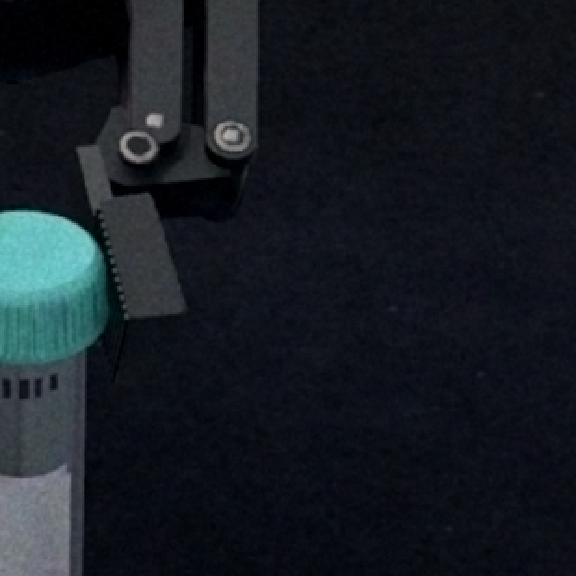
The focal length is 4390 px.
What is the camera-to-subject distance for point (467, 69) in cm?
100.2

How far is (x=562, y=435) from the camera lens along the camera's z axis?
0.89 meters

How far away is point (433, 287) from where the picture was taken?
36.58 inches

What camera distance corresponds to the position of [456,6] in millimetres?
1025

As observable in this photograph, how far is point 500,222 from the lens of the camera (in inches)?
37.44

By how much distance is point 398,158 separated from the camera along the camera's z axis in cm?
97.0

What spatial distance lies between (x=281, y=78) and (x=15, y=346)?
1.470ft

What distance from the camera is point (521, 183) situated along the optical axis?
3.163ft

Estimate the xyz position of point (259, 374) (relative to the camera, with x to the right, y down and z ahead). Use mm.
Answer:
(-6, 18, 900)

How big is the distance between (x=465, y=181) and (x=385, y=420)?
3.63 inches

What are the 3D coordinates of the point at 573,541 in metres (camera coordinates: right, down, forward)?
(0.056, 0.050, 0.859)

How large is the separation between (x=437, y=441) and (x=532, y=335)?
1.72 inches

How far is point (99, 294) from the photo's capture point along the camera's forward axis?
21.91 inches

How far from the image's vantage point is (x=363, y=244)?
0.94 m

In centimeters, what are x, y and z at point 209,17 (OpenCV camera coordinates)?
(-1.0, -3.6, 58.1)
